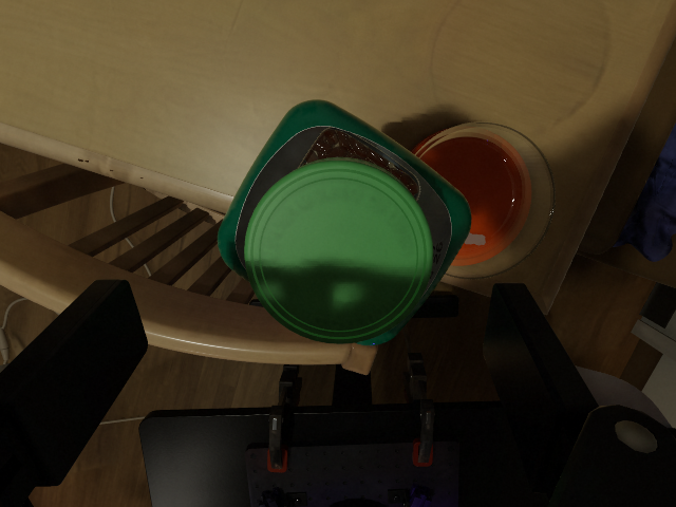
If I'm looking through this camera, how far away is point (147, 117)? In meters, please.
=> roughly 0.466m
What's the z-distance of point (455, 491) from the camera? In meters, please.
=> roughly 0.592m
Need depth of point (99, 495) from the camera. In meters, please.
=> roughly 1.561m
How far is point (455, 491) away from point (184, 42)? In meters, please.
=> roughly 0.676m
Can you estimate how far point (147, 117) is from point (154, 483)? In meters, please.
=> roughly 0.516m
